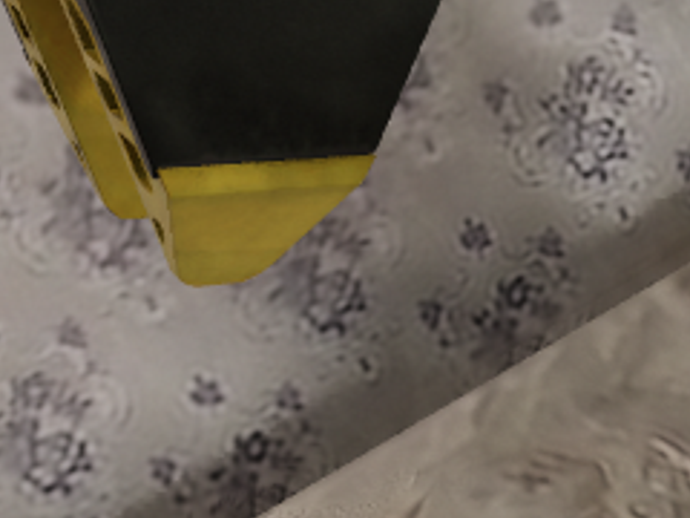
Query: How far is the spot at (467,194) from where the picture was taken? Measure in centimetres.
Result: about 62.9 centimetres
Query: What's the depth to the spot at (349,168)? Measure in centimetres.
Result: about 26.5 centimetres
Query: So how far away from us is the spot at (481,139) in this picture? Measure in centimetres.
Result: about 62.3 centimetres
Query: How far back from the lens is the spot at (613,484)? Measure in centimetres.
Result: about 50.0 centimetres
